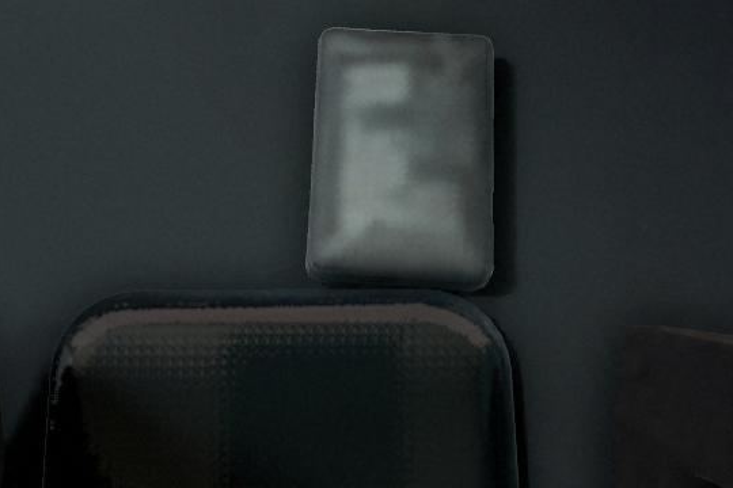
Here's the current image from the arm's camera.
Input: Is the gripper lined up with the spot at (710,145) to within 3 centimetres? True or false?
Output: false
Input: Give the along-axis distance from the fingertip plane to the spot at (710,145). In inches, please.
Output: 0.8
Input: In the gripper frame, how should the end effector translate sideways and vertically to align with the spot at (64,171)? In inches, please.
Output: left by 1.0; up by 0.6
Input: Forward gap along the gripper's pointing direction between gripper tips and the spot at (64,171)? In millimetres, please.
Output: 19
